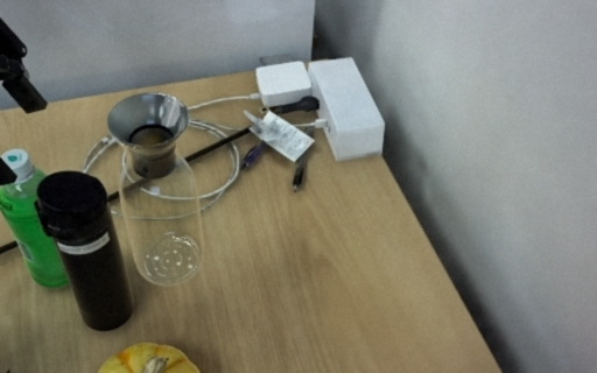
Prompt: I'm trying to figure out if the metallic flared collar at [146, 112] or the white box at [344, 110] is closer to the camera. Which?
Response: The metallic flared collar

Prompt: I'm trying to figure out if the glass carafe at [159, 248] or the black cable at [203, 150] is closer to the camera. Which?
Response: The glass carafe

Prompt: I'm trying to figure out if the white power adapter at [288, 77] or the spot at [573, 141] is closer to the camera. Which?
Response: The spot at [573, 141]

